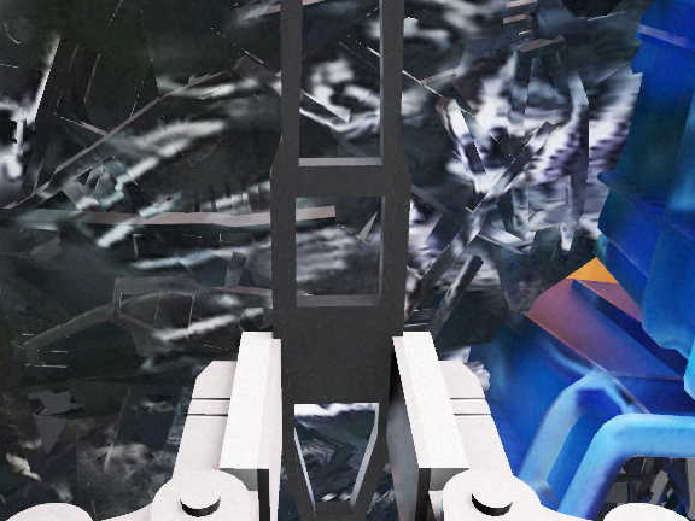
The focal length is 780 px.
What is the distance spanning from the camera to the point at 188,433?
11.5cm

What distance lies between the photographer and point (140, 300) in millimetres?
222

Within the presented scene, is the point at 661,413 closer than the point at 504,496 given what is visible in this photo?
No

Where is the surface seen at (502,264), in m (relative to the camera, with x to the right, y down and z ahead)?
(0.049, 0.001, 0.248)

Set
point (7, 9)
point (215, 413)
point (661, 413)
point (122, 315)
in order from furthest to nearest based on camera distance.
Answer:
point (661, 413) > point (122, 315) > point (7, 9) > point (215, 413)

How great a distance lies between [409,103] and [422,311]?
7.3 cm

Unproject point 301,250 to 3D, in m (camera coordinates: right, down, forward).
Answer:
(-0.013, -0.003, 0.220)

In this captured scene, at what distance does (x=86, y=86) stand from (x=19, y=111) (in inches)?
0.76

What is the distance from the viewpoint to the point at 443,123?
212mm

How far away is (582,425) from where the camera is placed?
23.5 centimetres

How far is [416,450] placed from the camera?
10.7 cm

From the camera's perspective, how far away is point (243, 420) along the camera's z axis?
112mm

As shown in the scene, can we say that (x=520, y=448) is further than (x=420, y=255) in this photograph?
Yes

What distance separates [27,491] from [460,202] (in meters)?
0.164

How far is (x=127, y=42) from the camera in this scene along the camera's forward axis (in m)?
0.189

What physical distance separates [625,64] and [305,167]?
0.142m

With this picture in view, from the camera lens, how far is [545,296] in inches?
12.65

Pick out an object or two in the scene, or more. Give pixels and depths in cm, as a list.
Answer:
- long dark link (315, 359): 13.4 cm
